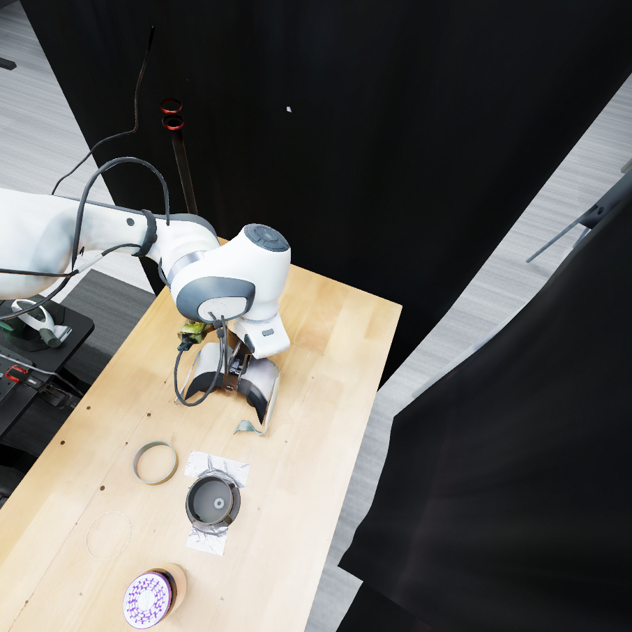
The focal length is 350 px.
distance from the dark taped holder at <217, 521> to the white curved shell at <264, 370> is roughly 29.0 cm
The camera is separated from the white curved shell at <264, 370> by 71.1 cm.
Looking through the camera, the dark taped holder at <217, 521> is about 56.5 cm away.
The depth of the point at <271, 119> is 72.9 cm.
